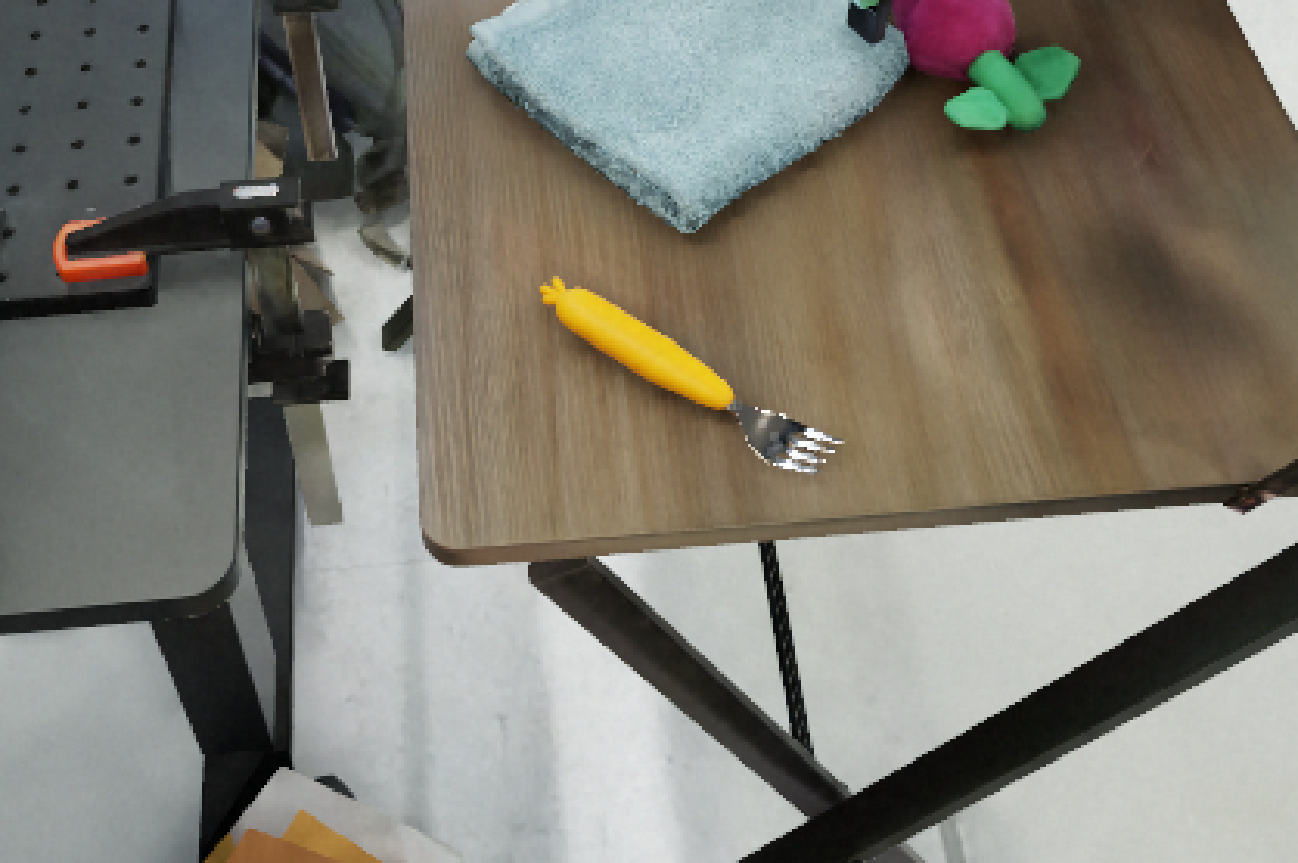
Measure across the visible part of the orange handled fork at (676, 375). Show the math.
Physical size ≈ 14.4 cm
Edges: (543, 296), (823, 462)
Size in the image = √((823 − 543)² + (462 − 296)²) = 326 px
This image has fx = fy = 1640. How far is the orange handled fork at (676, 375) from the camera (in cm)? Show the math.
Depth = focal length × physical size ÷ size in the image = 1640 × 14.4 ÷ 326 = 72.4 cm
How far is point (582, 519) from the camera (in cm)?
66.9
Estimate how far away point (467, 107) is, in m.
0.828
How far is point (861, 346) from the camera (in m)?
0.731
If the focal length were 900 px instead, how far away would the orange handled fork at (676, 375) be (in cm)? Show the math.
Depth = focal length × physical size ÷ size in the image = 900 × 14.4 ÷ 326 = 39.8 cm
